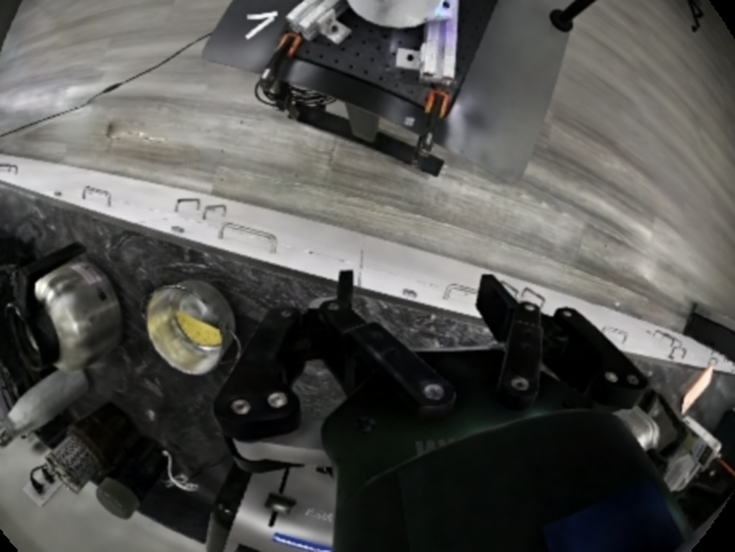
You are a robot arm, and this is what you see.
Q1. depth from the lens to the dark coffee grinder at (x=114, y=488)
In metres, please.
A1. Approximately 0.302 metres.

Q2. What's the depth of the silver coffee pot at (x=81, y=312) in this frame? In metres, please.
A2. I'd say 0.285 metres.

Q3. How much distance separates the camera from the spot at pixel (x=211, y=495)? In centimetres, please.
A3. About 48.1 centimetres from the camera.

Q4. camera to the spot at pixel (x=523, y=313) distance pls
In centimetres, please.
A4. It's about 11.7 centimetres away.

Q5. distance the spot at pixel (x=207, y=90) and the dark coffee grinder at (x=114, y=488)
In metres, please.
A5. It comes to 1.438 metres.

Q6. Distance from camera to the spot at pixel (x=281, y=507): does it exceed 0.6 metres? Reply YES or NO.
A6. NO.

